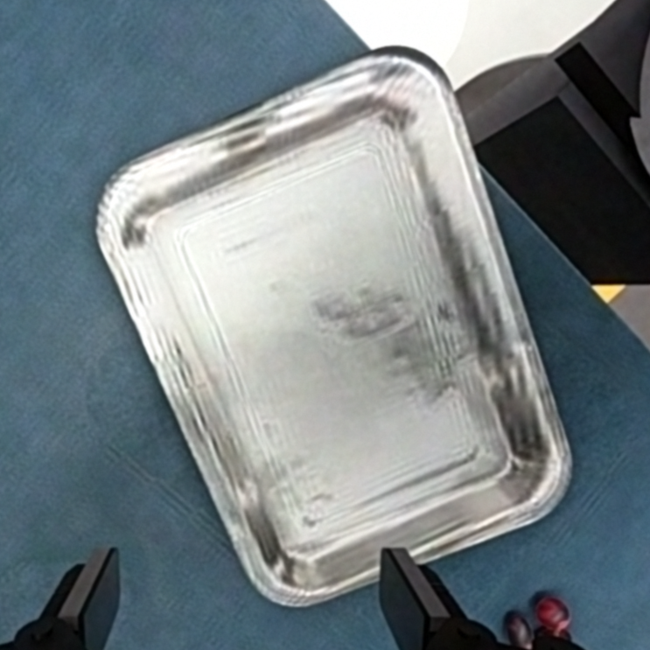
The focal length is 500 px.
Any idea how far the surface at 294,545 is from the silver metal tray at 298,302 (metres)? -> 0.146
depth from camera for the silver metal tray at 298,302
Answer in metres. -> 0.282
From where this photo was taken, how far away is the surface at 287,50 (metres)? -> 0.274
